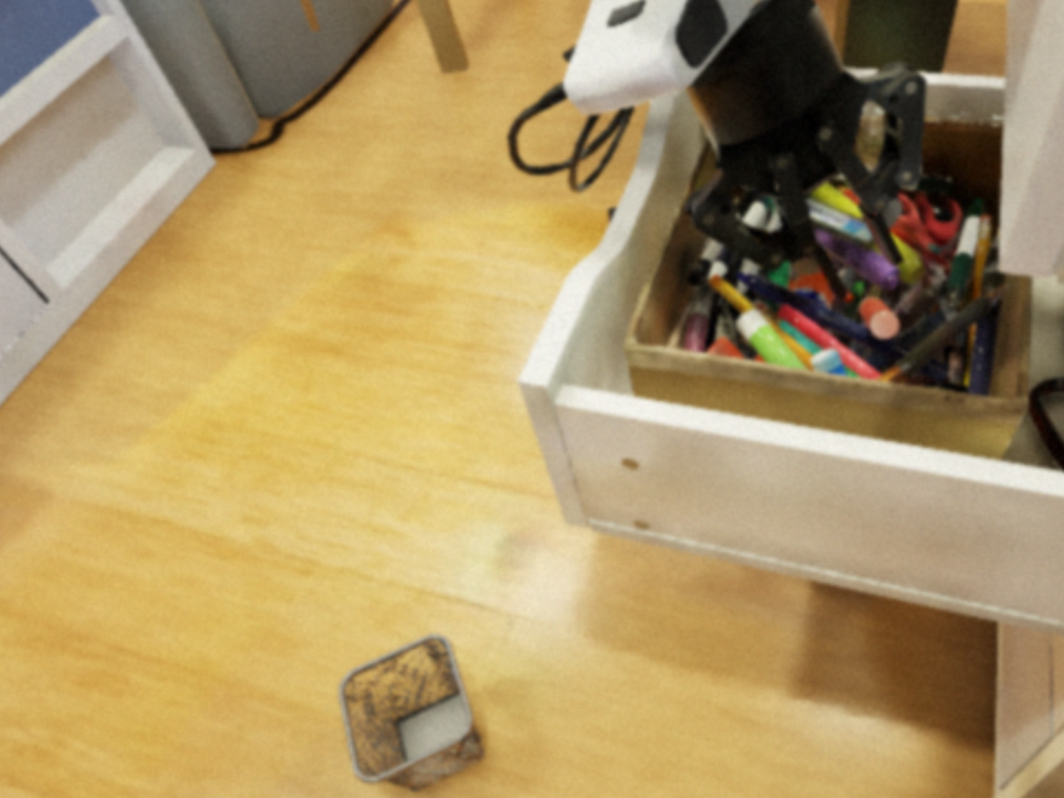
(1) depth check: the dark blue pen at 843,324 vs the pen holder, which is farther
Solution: pen holder
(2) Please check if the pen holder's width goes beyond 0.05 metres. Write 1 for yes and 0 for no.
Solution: 1
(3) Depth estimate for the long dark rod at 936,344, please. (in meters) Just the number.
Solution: 0.464
